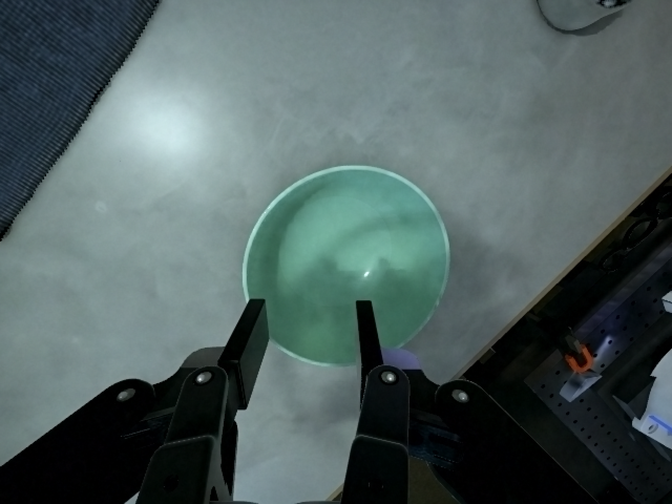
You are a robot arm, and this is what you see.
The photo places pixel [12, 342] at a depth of 0.239m.
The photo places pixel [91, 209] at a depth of 0.224m.
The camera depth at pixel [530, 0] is 0.247m.
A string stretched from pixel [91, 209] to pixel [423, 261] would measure 0.268m.
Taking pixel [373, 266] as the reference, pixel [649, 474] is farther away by 0.203m.
